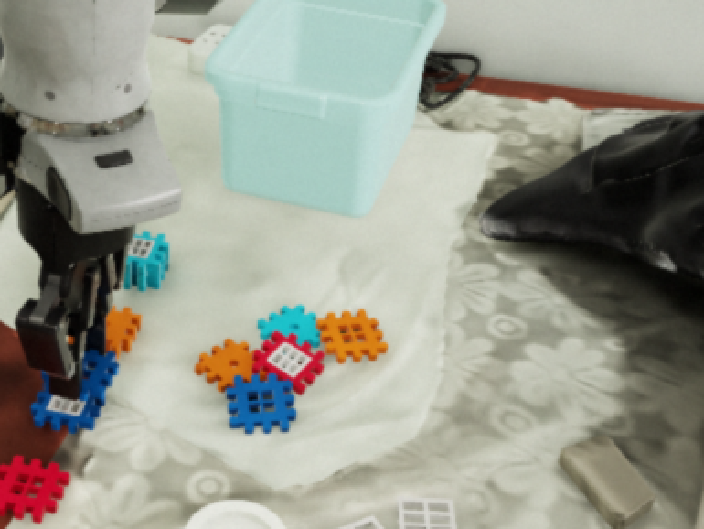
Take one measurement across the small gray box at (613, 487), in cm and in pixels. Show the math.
True size ≈ 6.6 cm
Edges: (577, 443), (638, 517)
Size in pixels = √((638 - 577)² + (517 - 443)²) = 96 px
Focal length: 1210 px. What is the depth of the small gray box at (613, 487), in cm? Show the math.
Distance = focal length × true size / size in pixels = 1210 × 6.6 / 96 = 83.2 cm
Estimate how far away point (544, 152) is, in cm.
115.6
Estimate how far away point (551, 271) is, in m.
1.01
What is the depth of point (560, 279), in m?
1.00
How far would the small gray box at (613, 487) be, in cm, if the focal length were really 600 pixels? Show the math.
Distance = focal length × true size / size in pixels = 600 × 6.6 / 96 = 41.2 cm
